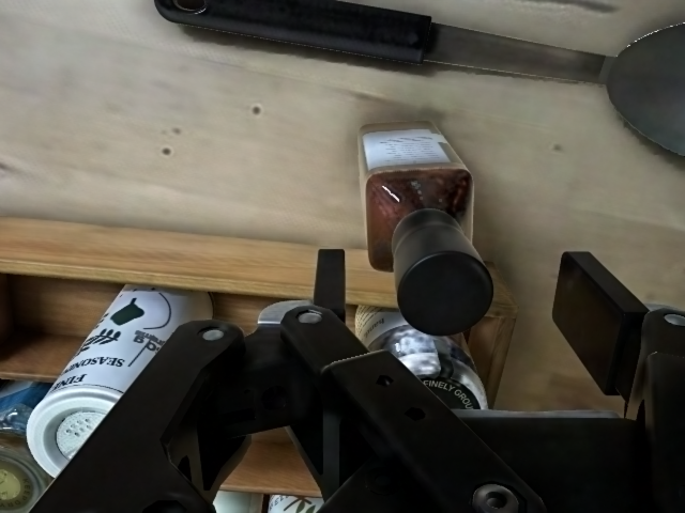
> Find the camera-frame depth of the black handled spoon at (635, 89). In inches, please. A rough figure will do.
~11 inches
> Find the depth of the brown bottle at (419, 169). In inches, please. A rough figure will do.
~8 inches
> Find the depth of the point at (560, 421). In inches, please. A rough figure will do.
~4 inches
